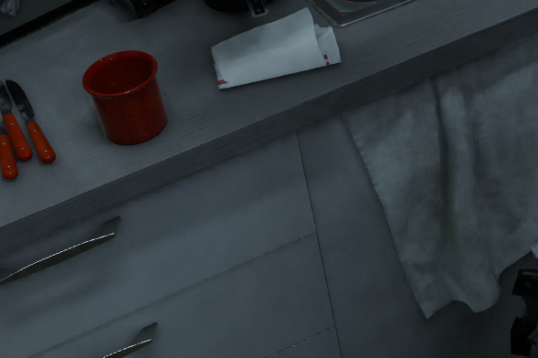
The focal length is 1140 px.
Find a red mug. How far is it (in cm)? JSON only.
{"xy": [121, 86], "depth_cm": 140.8}
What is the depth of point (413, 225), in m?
1.613
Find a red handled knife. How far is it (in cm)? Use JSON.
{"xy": [44, 149], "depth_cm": 137.8}
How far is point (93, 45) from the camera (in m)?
1.561
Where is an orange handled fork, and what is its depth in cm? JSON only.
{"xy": [27, 153], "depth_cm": 137.9}
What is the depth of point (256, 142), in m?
1.390
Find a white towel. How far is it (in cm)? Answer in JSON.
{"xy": [271, 57], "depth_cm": 144.8}
